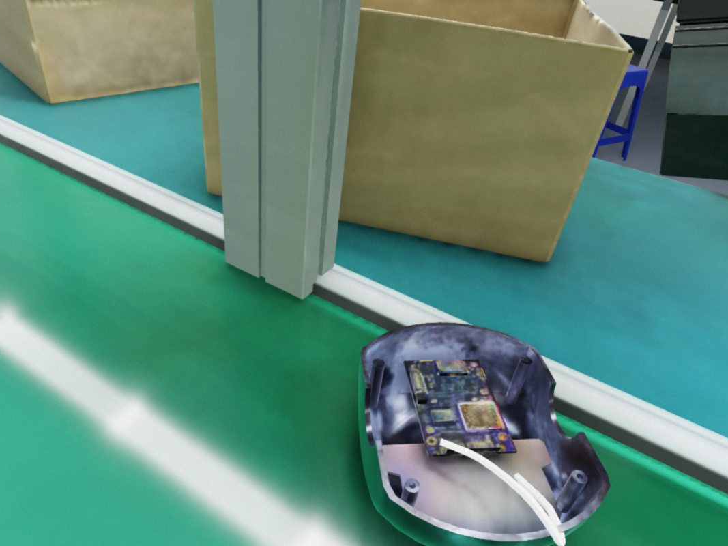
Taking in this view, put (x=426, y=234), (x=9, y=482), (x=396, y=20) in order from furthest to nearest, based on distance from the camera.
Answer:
(x=426, y=234) > (x=396, y=20) > (x=9, y=482)

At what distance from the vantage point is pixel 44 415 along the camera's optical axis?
25.0 centimetres

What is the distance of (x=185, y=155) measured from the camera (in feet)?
1.606

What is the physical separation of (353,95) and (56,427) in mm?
265

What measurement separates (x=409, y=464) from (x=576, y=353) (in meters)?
0.150

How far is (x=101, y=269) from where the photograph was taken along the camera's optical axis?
0.346 m

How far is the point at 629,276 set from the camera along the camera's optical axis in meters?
0.397

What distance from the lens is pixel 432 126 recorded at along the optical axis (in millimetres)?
357

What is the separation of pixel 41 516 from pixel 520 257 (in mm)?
334

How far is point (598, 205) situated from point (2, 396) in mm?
479

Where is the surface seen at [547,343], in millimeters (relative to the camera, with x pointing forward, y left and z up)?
(325, -113, -43)

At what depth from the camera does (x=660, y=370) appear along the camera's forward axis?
1.037ft

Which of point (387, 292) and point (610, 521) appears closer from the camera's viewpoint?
point (610, 521)

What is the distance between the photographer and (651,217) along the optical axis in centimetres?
48.2

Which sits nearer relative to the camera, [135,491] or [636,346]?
[135,491]

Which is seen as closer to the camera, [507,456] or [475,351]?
[507,456]

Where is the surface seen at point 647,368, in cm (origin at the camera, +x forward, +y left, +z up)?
(31.6, -16.9, -5.7)

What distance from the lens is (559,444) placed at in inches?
9.25

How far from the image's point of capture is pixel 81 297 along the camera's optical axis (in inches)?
12.67

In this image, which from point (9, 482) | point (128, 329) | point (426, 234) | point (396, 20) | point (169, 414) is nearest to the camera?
point (9, 482)

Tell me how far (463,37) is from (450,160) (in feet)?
0.263

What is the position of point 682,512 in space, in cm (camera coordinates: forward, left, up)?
(24.7, -14.8, -11.1)

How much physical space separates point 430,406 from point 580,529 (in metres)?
0.084
